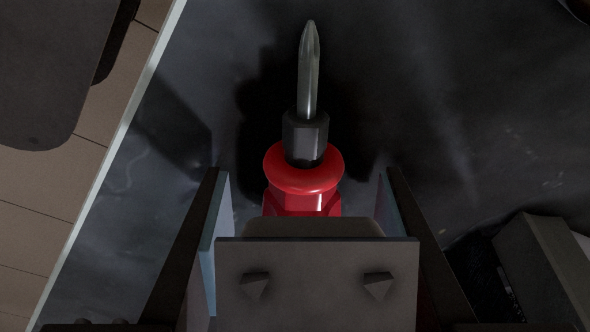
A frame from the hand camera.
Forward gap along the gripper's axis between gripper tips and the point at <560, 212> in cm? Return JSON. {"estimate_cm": 1.7}
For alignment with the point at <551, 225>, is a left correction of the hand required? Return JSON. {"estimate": false}
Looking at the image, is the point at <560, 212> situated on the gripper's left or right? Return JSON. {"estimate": "right"}
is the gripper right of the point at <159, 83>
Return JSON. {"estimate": true}
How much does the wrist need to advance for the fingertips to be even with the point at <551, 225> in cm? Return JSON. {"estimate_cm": 1.0}
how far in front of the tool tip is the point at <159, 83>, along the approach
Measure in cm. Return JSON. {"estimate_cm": 0.5}
